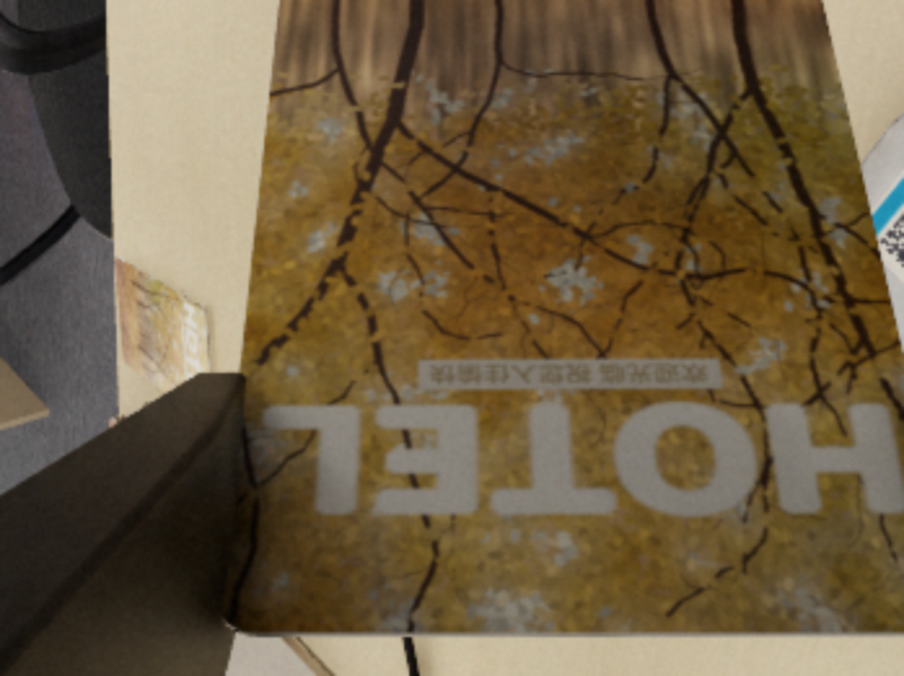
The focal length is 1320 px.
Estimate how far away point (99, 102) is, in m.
1.248
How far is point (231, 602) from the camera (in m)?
0.096
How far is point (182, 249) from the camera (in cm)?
55.6
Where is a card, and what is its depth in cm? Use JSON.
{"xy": [470, 218], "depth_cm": 11.6}
